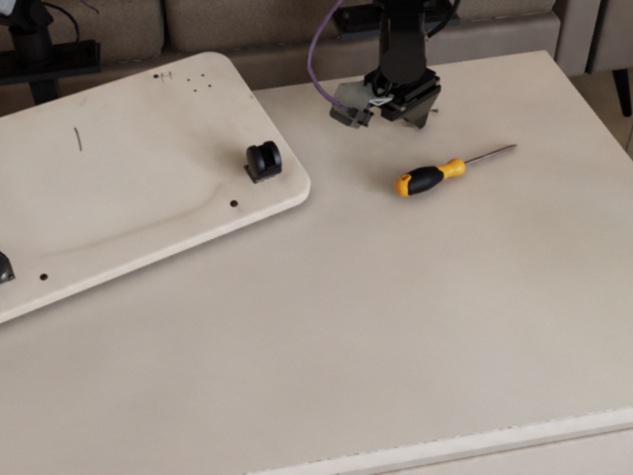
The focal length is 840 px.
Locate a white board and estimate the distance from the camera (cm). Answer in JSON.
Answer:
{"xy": [104, 201], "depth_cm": 107.3}

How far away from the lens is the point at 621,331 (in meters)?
0.964

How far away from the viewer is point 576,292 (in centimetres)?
100.9

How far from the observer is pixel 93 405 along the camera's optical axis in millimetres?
902

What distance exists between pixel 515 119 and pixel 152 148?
21.28 inches

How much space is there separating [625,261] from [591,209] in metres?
0.100

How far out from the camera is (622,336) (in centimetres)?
95.8

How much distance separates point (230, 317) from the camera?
0.991 meters

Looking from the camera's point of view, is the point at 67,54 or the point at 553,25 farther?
the point at 553,25

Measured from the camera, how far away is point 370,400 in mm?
901

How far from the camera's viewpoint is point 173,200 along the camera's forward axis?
1.085m

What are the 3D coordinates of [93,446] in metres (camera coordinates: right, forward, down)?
(-0.232, 0.864, 0.218)

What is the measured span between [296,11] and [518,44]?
0.485m

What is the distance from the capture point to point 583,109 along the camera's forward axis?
128.0cm

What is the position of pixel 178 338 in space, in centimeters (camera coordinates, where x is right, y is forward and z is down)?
(-16.1, 96.9, 11.8)

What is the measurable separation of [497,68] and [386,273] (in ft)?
1.645

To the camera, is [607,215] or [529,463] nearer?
[529,463]

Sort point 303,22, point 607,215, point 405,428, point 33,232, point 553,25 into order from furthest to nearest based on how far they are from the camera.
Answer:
point 553,25 → point 303,22 → point 607,215 → point 33,232 → point 405,428
